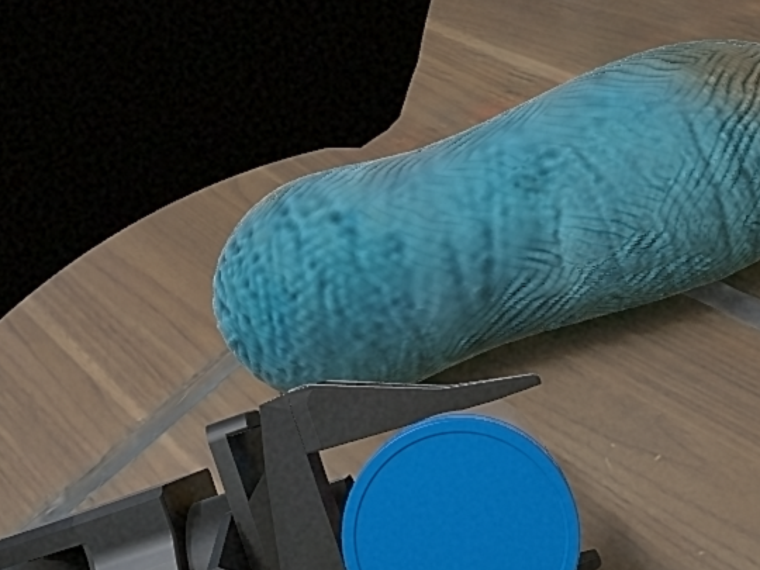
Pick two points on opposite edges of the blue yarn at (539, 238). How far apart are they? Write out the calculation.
True size ≈ 10.8 cm
Opposite edges: (498, 115), (569, 325)
Size in the image = √((569 - 498)² + (325 - 115)²) = 222 px
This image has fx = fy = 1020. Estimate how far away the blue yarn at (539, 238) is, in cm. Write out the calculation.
Depth = focal length · true size / size in the image = 1020 · 10.8 / 222 = 49.6 cm
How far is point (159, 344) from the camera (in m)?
0.618
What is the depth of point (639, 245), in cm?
46.5
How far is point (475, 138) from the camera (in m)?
0.492
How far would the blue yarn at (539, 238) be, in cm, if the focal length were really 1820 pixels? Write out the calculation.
Depth = focal length · true size / size in the image = 1820 · 10.8 / 222 = 88.5 cm
